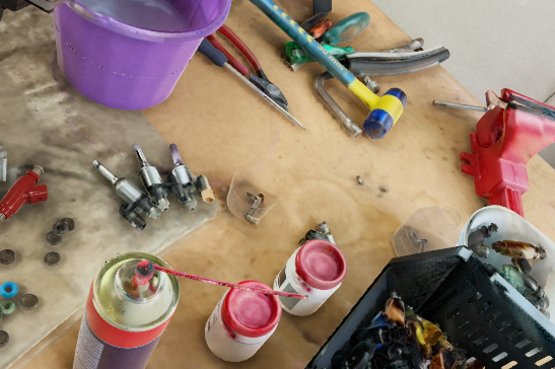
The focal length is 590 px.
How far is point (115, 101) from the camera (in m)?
0.610
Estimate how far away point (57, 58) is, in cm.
62.9
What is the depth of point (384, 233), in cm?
69.0
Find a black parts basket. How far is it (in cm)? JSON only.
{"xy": [426, 289], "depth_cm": 58.3}
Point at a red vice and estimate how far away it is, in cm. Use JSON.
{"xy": [496, 133], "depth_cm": 81.2}
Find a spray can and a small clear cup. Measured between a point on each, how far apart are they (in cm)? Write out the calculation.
Spray can: pixel (114, 351), depth ≈ 38.3 cm
Small clear cup: pixel (257, 186), depth ≈ 64.0 cm
Gap in the image plane ≈ 14.2 cm
Depth gap = 64.0 - 38.3 = 25.7 cm
Total distance = √(gap in the image plane² + depth gap²) = √(14.2² + 25.7²) = 29.4 cm
